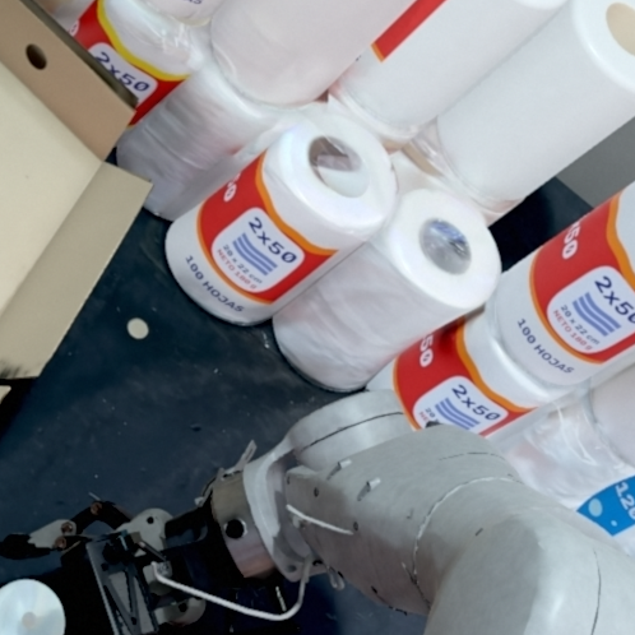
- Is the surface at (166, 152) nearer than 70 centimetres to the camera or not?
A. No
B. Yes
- A
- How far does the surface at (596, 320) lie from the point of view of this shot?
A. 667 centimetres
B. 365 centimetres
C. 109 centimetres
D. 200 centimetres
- C
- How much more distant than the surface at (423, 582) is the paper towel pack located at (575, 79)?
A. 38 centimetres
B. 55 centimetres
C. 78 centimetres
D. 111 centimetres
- A
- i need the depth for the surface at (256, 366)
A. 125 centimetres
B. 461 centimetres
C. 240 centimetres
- A
